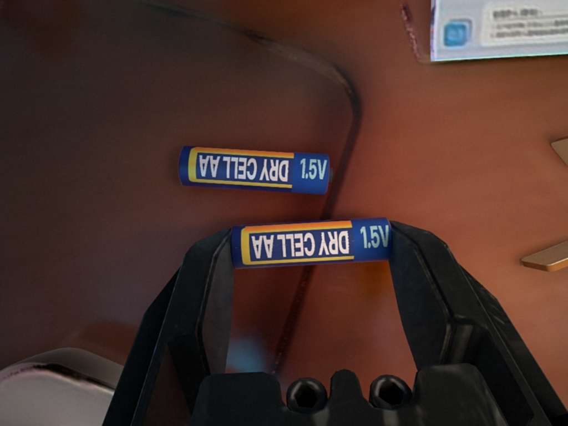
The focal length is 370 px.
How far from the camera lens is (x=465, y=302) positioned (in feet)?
0.25

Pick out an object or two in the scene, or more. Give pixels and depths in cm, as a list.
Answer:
- blue battery (272, 166): 12.0 cm

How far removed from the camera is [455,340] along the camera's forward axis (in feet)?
0.24

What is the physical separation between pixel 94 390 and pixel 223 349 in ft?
0.15

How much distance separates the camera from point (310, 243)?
0.11m

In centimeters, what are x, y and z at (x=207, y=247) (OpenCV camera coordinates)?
(-2.0, 0.9, 9.9)

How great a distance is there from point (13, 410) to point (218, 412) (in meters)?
0.10

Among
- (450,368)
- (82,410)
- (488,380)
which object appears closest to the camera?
(450,368)

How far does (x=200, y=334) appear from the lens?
0.07 m

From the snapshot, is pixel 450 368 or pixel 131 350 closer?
pixel 450 368

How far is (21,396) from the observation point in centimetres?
11.0

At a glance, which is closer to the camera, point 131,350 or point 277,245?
point 131,350

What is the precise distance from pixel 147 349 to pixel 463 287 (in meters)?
0.07

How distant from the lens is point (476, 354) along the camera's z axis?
0.243 feet

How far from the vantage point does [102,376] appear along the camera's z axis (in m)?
0.12

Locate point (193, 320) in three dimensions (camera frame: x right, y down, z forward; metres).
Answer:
(-0.018, 0.022, 0.075)

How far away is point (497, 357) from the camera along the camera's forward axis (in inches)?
2.61
